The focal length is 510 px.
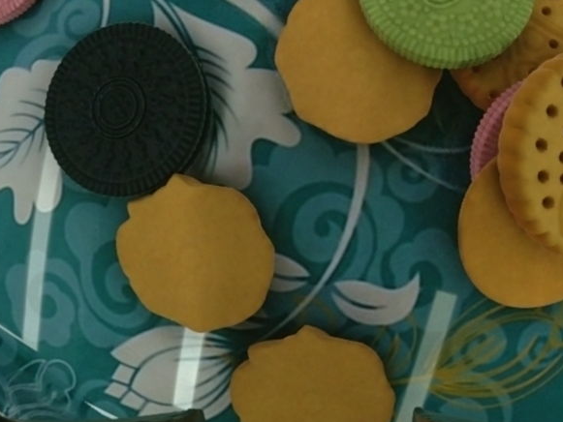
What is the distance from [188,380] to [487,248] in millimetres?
90

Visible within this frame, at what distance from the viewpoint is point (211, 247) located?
0.125m

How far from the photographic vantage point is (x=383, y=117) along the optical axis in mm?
120

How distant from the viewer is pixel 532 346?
130 mm

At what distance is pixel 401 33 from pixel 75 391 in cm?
13.8

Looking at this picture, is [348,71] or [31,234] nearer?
[348,71]

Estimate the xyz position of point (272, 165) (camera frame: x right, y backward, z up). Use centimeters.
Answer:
(-0.2, -13.5, 1.2)

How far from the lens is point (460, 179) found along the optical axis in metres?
0.130

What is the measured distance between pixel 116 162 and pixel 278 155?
0.042 m

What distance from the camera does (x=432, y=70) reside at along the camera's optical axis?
0.119m

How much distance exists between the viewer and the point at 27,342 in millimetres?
146

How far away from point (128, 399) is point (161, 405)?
1.1 cm

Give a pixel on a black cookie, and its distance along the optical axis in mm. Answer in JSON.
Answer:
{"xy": [145, 115], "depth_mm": 125}

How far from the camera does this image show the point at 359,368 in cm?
12.4

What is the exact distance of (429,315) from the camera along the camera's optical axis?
132 mm

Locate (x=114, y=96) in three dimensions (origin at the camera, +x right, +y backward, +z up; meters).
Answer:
(-0.044, -0.126, 0.029)
